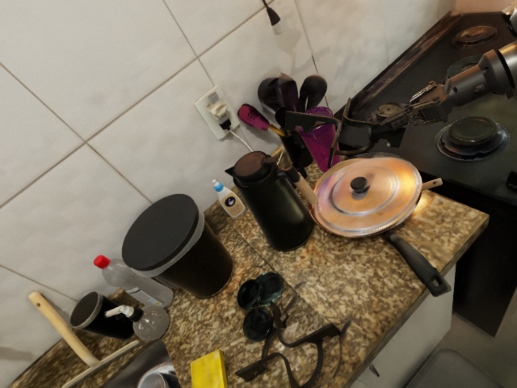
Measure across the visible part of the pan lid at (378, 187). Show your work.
Physical size ≈ 26.1 cm
Edges: (316, 219), (416, 169)
Size in pixels = sqrt((416 - 316)^2 + (219 - 169)^2) = 112 px
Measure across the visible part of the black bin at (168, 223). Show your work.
Physical size ≈ 20.7 cm
Edges: (127, 265), (193, 199)
Size in pixels = sqrt((193 - 127)^2 + (265 - 199)^2) = 93 px
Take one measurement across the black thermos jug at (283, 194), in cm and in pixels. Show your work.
Physical size ≈ 15.2 cm
Edges: (252, 214), (306, 181)
Size in pixels = sqrt((306 - 252)^2 + (214 - 181)^2) = 63 px
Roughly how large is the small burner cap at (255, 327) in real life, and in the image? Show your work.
Physical size ≈ 7.7 cm
Edges: (246, 337), (270, 312)
Size in pixels = sqrt((270 - 246)^2 + (337 - 312)^2) = 35 px
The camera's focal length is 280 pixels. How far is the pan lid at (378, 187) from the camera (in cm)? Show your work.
Depth = focal length * physical size / size in pixels = 280 * 26.1 / 112 = 65.2 cm
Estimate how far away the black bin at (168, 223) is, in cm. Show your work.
Depth = focal length * physical size / size in pixels = 280 * 20.7 / 93 = 62.3 cm
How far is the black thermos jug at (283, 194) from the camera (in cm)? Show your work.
Depth = focal length * physical size / size in pixels = 280 * 15.2 / 63 = 67.6 cm
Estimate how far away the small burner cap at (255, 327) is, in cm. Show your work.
Depth = focal length * physical size / size in pixels = 280 * 7.7 / 35 = 61.6 cm
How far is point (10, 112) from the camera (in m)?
0.56
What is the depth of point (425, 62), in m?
1.04
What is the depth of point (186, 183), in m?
0.82
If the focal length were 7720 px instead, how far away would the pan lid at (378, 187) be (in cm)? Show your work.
Depth = focal length * physical size / size in pixels = 7720 * 26.1 / 112 = 1799.0 cm
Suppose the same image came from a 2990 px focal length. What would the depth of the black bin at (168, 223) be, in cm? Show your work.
Depth = focal length * physical size / size in pixels = 2990 * 20.7 / 93 = 665.5 cm
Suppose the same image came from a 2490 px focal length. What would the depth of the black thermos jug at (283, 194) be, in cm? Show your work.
Depth = focal length * physical size / size in pixels = 2490 * 15.2 / 63 = 600.8 cm
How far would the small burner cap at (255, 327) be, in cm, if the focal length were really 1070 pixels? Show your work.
Depth = focal length * physical size / size in pixels = 1070 * 7.7 / 35 = 235.4 cm
